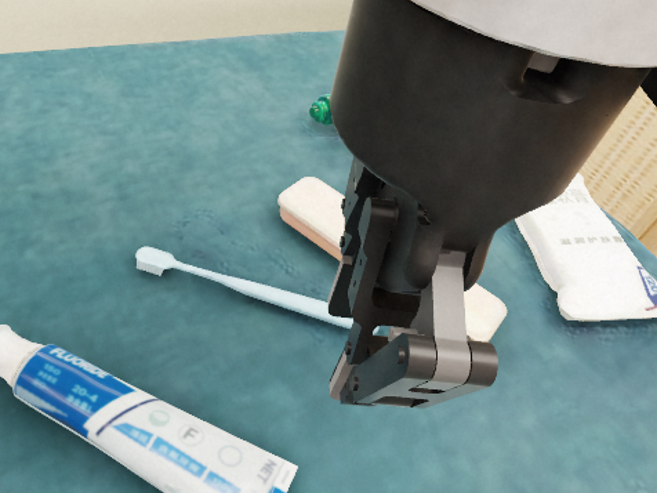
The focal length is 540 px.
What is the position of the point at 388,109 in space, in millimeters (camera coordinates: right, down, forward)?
(14, -33, 129)

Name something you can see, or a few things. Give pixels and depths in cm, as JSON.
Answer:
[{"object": "white packet", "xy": [556, 234], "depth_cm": 50.1}, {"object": "light blue toothbrush", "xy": [296, 304], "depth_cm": 40.7}]

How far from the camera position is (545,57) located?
0.114m

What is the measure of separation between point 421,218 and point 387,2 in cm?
5.7

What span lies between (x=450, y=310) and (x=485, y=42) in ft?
0.230

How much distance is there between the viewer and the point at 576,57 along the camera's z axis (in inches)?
3.99

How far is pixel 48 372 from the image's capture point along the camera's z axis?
12.05 inches

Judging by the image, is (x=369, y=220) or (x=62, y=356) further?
(x=62, y=356)

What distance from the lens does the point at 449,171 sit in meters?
0.131

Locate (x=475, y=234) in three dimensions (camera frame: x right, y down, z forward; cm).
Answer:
(3.9, -0.3, 14.5)

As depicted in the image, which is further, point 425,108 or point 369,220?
point 369,220

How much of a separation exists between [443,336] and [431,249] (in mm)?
23

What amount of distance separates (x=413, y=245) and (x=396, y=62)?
51 millimetres

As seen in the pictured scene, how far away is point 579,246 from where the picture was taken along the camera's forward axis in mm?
492

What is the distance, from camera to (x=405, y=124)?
128 mm

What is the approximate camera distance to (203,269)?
1.337ft

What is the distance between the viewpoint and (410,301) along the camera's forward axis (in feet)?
0.635

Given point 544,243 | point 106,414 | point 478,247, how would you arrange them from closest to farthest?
point 478,247 < point 106,414 < point 544,243
